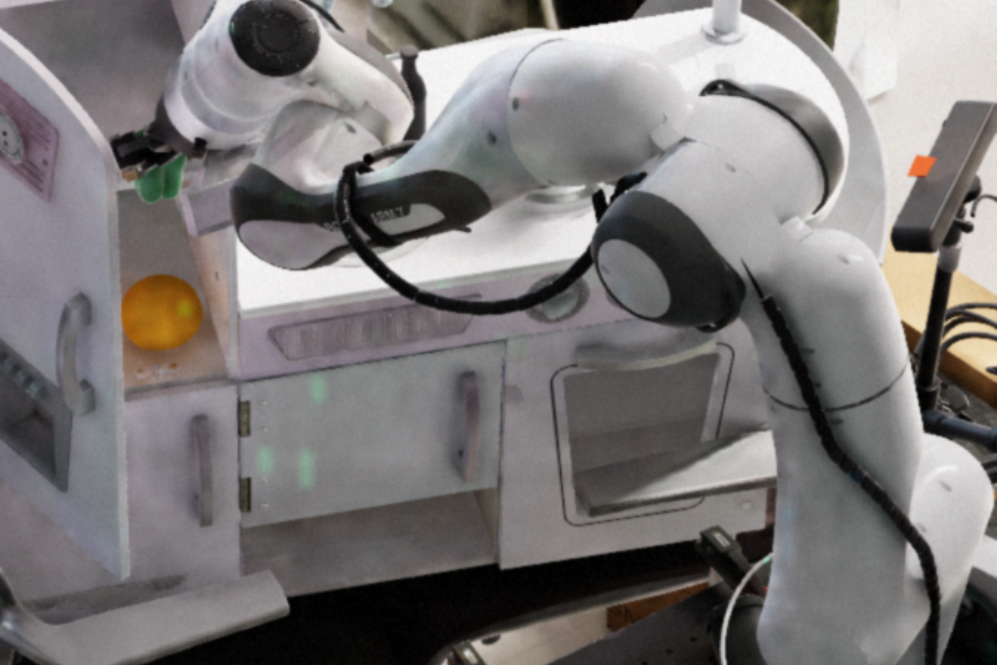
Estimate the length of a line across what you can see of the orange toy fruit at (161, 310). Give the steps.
Real span ≈ 6.6 cm
Edge pixels: (161, 275), (161, 349)
Apparent span = 349 - 275 = 74 px
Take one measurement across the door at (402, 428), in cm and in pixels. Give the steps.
Real span ≈ 24.0 cm
Edge pixels: (239, 453), (500, 414)
Apparent span = √((500 - 239)² + (453 - 414)²) = 264 px
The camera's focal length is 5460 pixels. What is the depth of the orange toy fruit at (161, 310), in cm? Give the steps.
Distance = focal length × real span / apparent span = 5460 × 6.6 / 74 = 487.0 cm
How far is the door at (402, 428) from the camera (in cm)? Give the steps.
Distance = focal length × real span / apparent span = 5460 × 24.0 / 264 = 496.4 cm
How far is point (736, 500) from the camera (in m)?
5.04
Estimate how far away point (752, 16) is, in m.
5.19
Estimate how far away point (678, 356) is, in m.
4.86
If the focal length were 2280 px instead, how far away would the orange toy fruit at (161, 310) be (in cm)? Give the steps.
Distance = focal length × real span / apparent span = 2280 × 6.6 / 74 = 203.4 cm
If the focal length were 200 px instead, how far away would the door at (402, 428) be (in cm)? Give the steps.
Distance = focal length × real span / apparent span = 200 × 24.0 / 264 = 18.2 cm
